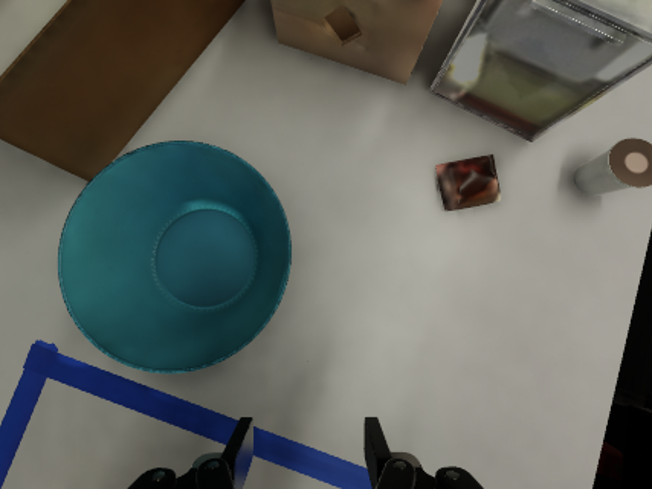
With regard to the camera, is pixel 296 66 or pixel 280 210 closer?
pixel 280 210

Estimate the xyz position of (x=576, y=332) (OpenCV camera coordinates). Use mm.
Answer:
(231, 81, 301)

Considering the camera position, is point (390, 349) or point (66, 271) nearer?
point (66, 271)

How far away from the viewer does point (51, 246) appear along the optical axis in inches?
11.90

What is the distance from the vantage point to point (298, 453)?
0.28 m

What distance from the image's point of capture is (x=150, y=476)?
119mm

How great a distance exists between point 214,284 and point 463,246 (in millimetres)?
240

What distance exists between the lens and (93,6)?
8.47 inches

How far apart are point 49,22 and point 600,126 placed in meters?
0.47

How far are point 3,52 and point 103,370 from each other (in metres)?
0.26

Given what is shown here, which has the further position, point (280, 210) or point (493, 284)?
point (493, 284)

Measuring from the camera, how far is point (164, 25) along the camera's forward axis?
26.9 cm

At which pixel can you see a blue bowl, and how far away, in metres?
(162, 284), 0.297 metres

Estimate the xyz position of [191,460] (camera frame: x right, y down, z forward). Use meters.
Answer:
(-0.121, 0.194, 0.283)

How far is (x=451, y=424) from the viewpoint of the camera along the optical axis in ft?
0.95

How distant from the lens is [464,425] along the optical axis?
0.952ft

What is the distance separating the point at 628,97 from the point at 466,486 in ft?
1.33

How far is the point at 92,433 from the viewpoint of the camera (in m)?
0.28

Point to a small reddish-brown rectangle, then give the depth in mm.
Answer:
(455, 182), 300 mm
